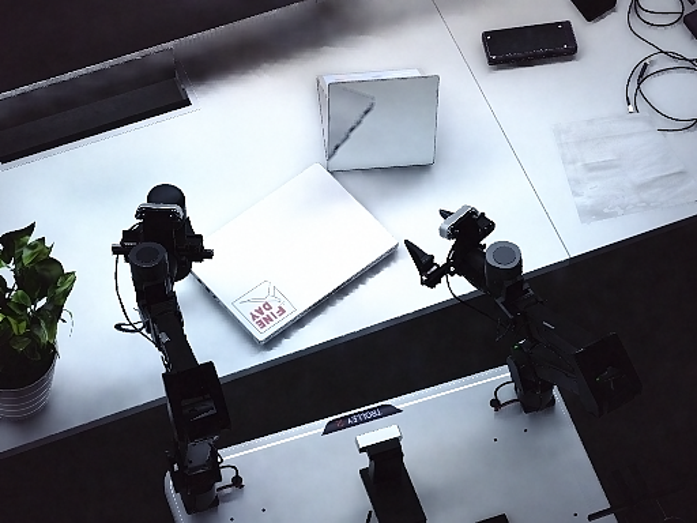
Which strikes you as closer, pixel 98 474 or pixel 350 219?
pixel 350 219

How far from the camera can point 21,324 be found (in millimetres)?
4056

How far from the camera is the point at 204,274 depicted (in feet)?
14.635

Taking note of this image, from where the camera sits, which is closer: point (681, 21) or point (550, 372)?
point (550, 372)

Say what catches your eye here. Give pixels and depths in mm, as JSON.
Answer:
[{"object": "thin whitish sheet", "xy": [622, 180], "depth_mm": 4621}, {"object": "green plant", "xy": [26, 373], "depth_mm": 4219}, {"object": "black box", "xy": [523, 45], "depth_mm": 4740}, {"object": "laptop", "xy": [274, 240], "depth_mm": 4502}]

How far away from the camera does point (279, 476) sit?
427.9 centimetres

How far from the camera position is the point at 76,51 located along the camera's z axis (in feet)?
15.199

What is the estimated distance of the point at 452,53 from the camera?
15.619 feet

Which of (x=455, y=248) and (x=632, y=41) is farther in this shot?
(x=632, y=41)

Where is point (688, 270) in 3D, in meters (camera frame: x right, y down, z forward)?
(0.724, 0.019, 5.404)

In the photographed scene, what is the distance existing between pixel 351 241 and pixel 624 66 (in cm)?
66.0

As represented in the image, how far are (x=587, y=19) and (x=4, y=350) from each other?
1366mm

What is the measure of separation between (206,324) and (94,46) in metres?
0.586

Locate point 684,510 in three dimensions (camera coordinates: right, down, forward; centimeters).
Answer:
(67.5, 50.0, 510.5)

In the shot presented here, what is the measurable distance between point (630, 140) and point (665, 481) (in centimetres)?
82.5

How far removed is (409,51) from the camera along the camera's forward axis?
4.761 m

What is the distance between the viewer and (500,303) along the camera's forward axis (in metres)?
4.242

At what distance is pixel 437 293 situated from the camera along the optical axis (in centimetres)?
448.3
